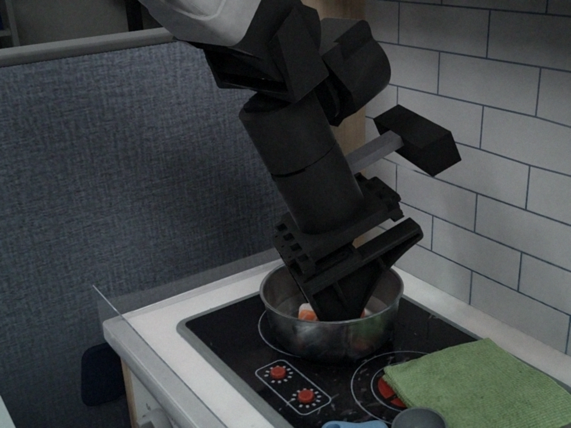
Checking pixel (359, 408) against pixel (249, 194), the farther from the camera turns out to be pixel (249, 194).
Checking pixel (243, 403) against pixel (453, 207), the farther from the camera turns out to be pixel (453, 207).
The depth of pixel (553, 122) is 50.6 centimetres.
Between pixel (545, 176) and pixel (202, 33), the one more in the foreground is pixel (202, 33).
